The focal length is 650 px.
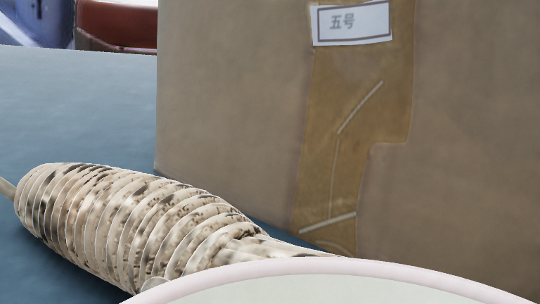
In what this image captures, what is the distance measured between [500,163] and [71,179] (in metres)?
0.162

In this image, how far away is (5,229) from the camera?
11.49 inches

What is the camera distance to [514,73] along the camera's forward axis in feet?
0.732

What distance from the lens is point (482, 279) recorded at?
0.246 metres

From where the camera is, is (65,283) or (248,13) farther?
(248,13)

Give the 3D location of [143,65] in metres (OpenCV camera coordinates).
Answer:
(-0.123, -0.085, 0.636)

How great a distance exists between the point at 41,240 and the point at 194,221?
9.6 centimetres

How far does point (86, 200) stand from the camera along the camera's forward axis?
0.239 metres

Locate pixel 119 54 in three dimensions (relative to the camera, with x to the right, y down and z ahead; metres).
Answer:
(-0.156, -0.101, 0.675)

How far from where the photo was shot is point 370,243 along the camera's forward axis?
0.279m

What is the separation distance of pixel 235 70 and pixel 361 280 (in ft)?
0.746

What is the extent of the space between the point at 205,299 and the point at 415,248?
18.9 centimetres

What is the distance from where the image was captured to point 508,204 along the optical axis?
0.767 feet

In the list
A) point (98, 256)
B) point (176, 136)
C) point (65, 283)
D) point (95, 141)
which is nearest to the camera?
point (98, 256)

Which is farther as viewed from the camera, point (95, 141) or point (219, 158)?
point (95, 141)

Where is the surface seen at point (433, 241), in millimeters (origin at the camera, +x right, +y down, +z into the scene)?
(65, 36, 258)

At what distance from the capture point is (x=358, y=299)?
0.095 meters

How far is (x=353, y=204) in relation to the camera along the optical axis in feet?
0.924

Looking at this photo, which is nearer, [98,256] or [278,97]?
[98,256]

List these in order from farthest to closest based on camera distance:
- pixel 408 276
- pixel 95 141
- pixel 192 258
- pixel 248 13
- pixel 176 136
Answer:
pixel 95 141, pixel 176 136, pixel 248 13, pixel 192 258, pixel 408 276

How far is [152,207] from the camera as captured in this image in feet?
0.729
